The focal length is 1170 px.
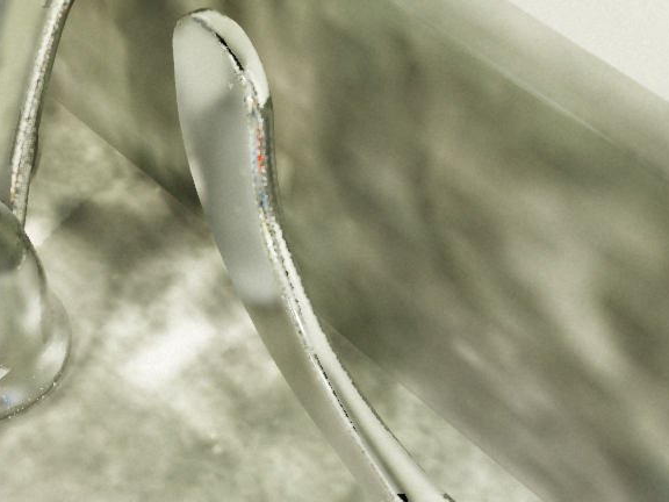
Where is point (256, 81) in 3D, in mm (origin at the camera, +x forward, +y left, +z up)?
(178, 12, 26)

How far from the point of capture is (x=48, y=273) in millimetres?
284

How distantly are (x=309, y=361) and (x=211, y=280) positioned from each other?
3.82 inches

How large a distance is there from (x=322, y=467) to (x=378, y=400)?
23 mm

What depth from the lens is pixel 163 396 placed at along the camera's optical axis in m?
0.267

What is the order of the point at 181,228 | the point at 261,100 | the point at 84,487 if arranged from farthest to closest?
the point at 181,228
the point at 84,487
the point at 261,100

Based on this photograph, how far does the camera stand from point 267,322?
20.6 centimetres

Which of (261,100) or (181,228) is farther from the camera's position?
(181,228)

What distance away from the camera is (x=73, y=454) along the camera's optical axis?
0.255 m

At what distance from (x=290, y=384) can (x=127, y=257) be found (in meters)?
0.096

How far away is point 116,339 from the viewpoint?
275 mm

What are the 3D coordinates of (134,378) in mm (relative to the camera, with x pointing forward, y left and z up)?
(269, 46, -29)

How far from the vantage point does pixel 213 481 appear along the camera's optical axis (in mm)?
255

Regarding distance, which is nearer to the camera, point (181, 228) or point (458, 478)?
point (458, 478)

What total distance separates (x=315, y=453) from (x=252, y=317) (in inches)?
2.43

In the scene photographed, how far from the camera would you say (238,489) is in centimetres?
25.5

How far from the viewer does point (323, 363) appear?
0.196m

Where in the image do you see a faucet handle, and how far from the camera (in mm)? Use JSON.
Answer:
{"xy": [213, 108], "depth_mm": 190}
